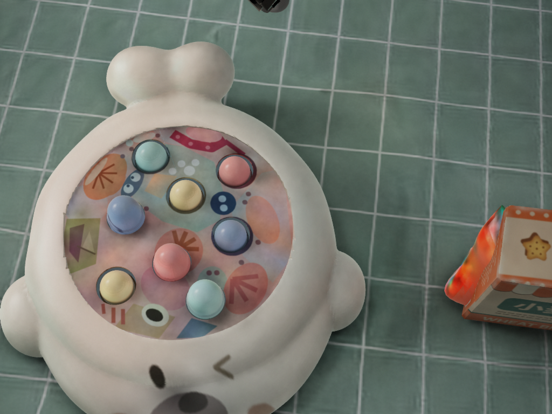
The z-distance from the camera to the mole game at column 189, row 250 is 0.465 m.
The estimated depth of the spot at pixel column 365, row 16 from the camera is 0.592 m.
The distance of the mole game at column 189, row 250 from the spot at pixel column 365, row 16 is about 0.247 m.
